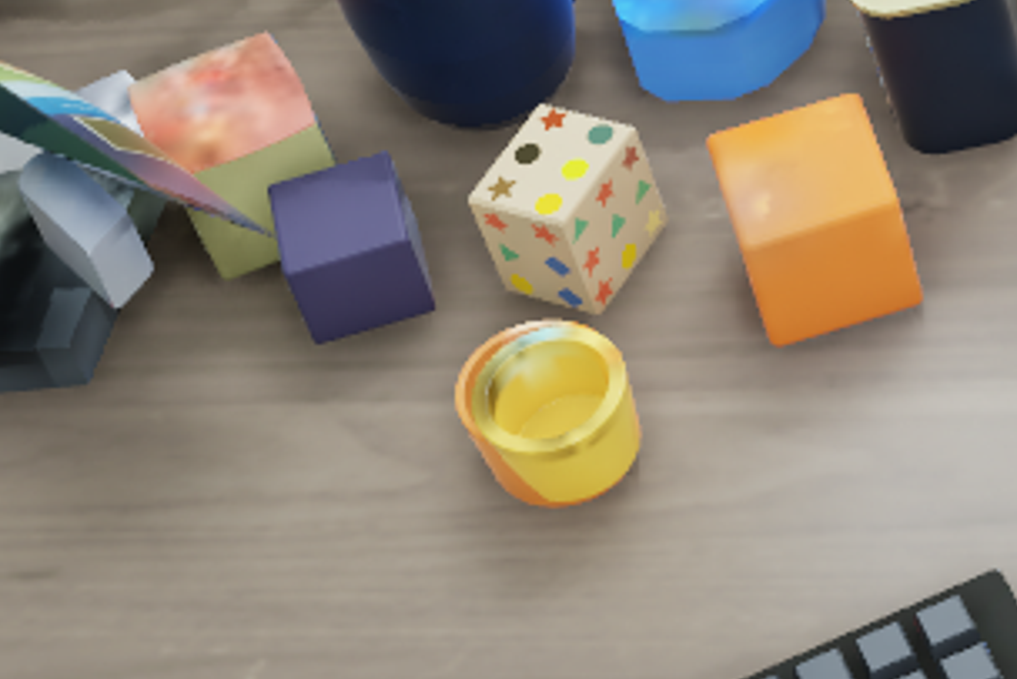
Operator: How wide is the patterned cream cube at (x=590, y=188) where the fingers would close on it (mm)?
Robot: 61 mm
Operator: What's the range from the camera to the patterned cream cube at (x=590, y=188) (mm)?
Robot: 1139 mm
